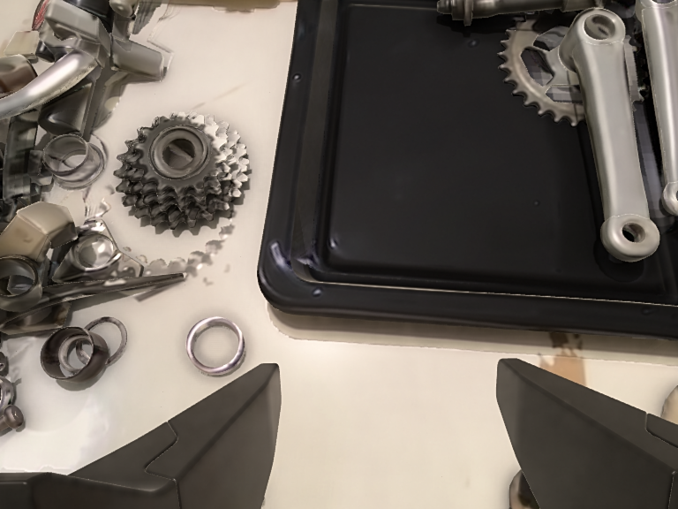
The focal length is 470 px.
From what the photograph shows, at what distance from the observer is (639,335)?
0.891ft

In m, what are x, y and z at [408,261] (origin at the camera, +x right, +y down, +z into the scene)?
(0.046, 0.004, 0.316)

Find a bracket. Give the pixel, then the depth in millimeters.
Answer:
(15, 259), 267 millimeters

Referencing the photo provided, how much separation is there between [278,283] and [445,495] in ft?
0.512

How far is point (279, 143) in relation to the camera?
0.316m

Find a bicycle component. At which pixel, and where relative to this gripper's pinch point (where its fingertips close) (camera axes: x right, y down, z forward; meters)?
(90, 42), offset (-0.191, -0.183, 0.232)

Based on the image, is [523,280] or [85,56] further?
[85,56]

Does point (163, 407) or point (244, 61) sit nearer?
point (163, 407)

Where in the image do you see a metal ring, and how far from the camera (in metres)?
(203,325), 0.303 metres

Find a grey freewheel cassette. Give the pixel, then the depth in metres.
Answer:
(204,155), 0.316 metres

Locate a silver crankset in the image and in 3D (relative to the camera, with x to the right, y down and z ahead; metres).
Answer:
(579, 59), at (0.174, -0.140, 0.341)

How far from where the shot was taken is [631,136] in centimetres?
31.4

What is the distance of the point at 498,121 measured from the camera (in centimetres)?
35.6

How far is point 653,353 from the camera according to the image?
299mm

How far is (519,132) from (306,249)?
183 millimetres

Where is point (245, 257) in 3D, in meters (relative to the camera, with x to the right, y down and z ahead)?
(-0.064, 0.002, 0.325)

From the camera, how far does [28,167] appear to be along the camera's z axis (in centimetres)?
32.9

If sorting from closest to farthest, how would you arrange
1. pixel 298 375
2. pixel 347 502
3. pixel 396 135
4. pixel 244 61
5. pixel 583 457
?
1. pixel 583 457
2. pixel 347 502
3. pixel 298 375
4. pixel 396 135
5. pixel 244 61

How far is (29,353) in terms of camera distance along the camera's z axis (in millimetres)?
303

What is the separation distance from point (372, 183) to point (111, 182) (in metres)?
0.191

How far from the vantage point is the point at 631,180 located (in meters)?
0.303

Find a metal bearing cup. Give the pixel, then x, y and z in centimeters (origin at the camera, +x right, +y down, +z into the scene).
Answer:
(82,375), at (-15.4, 7.3, 28.4)

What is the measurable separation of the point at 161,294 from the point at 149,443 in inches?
10.43
